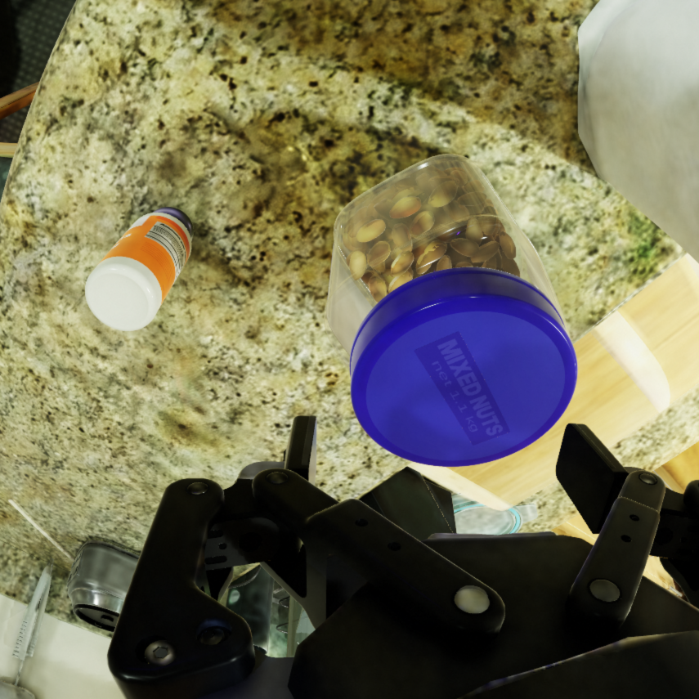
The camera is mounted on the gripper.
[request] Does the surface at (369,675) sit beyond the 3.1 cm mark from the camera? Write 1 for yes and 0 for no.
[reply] 1
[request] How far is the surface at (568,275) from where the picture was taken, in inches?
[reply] It's 14.8 in away.
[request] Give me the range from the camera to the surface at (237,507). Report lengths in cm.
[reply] I'd estimate 10.7 cm.
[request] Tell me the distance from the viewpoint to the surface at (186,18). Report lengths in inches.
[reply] 10.2 in or so.
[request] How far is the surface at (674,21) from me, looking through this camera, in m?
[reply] Somewhere near 0.170 m.
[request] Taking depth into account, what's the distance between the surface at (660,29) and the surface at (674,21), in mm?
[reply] I'd say 10 mm.
